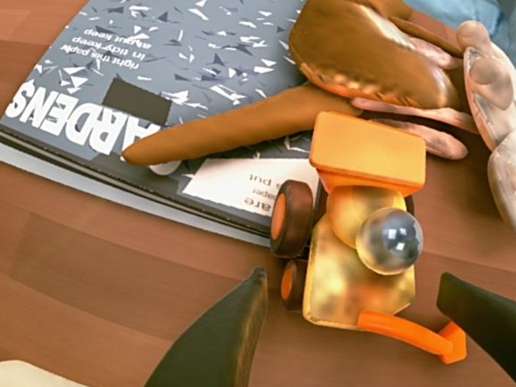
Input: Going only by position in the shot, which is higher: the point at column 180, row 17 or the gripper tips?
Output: In the shot, the point at column 180, row 17 appears higher than the gripper tips.
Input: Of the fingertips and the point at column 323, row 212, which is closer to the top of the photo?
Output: The point at column 323, row 212 is closer to the top edge than the fingertips.
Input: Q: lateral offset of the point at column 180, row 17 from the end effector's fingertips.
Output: The horizontal offset in the image from the tool tip to the point at column 180, row 17 is 0.124 meters left.
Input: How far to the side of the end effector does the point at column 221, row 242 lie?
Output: Measured sideways from the fingers, the position of the point at column 221, row 242 is 0.071 meters left.
